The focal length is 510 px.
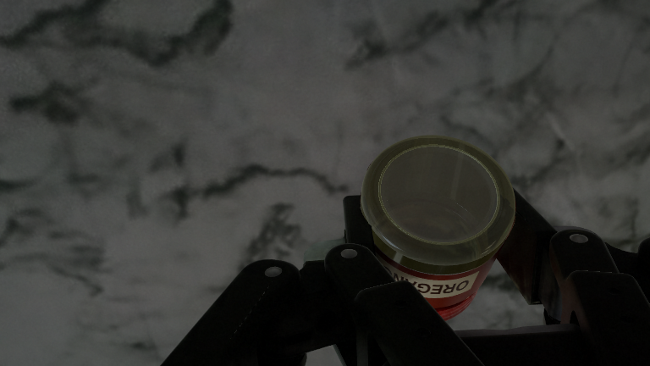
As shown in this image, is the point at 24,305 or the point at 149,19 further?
the point at 24,305

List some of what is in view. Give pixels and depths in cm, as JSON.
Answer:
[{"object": "container", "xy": [420, 207], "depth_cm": 14.7}]

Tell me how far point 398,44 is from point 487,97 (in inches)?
1.79

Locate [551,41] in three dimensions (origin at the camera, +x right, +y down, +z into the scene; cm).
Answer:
(9.3, -5.8, 21.0)

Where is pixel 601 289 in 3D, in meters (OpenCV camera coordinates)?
(0.052, 0.020, 0.097)

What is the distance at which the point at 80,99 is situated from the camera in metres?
0.211

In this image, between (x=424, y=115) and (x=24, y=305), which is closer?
(x=424, y=115)

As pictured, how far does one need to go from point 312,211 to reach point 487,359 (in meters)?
0.149

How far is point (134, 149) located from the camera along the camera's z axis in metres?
0.220

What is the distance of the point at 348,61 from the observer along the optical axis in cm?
21.0

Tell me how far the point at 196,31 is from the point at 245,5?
0.072 feet

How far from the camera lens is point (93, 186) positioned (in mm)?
225

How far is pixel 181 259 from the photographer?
0.240 metres

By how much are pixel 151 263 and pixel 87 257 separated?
1.14 inches

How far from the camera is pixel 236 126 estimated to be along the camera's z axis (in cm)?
21.8

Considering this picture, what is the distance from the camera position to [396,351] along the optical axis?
0.278 feet

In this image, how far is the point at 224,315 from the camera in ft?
0.338
